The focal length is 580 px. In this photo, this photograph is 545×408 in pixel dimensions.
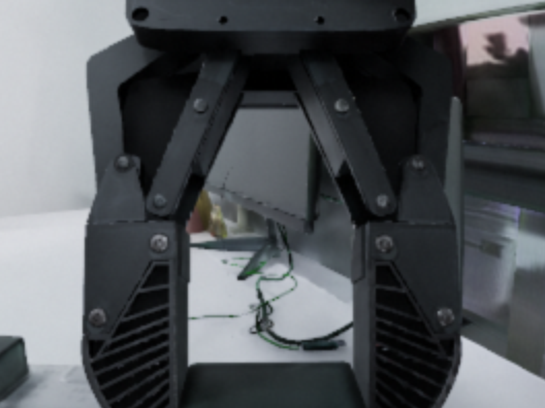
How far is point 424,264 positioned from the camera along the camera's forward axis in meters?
0.14

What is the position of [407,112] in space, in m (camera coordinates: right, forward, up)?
(0.039, 0.163, 0.027)

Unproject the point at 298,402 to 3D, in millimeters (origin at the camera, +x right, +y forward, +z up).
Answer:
(7, 137, -49)

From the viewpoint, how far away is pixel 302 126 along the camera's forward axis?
2.211 feet

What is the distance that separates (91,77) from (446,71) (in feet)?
0.33

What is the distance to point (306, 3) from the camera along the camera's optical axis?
145mm

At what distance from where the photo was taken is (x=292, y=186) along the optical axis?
0.70m

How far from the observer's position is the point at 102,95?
0.16m

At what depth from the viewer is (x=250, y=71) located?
0.18 metres

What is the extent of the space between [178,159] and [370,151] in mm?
49

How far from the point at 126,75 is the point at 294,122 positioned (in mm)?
545

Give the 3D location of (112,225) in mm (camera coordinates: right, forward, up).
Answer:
(-41, 144, -5)

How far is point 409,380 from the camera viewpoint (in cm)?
13.9

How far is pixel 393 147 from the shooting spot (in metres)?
0.16

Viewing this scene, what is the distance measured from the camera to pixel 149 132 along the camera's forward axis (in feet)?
0.52
